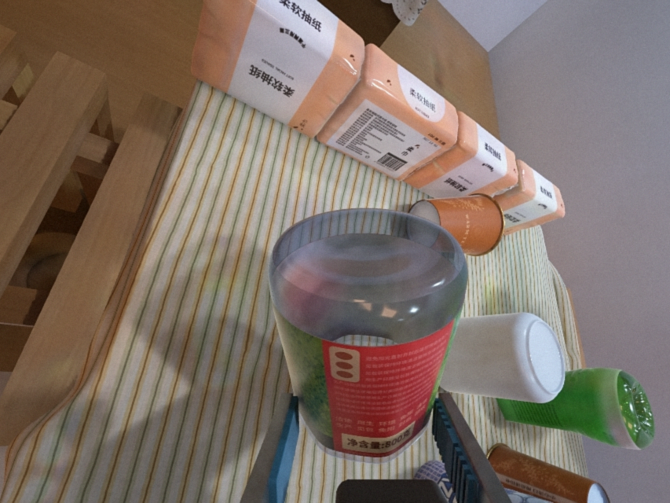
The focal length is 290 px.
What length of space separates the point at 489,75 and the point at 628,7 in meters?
0.525

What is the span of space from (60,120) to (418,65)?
1169 mm

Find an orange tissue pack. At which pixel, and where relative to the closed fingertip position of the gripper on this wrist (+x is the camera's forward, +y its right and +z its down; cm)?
[268,50], offset (6.1, -6.4, -22.9)

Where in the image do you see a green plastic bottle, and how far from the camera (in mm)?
(625, 422), 237 mm

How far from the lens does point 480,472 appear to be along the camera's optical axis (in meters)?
0.104

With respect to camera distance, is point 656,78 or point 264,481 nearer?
point 264,481

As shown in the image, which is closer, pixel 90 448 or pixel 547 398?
pixel 90 448

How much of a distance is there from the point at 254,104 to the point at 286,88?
0.037 metres

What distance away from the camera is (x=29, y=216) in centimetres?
19.0

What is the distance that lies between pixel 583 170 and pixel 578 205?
0.417 ft

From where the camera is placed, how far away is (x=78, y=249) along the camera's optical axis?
193mm

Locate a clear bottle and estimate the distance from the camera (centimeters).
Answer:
(371, 391), 11.0 centimeters

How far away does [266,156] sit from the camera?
0.259 meters

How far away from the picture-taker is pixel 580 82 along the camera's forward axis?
105.9 cm

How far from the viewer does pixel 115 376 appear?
16.8cm

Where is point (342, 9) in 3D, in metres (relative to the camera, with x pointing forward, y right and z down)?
(0.809, 0.024, -0.673)

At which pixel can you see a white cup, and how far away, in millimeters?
[476, 363], 247 millimeters

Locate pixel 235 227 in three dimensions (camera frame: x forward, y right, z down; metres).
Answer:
(0.227, -0.076, -0.018)

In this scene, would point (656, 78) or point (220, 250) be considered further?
point (656, 78)

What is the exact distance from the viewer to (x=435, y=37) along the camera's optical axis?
121.9cm

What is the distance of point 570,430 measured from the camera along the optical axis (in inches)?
11.02
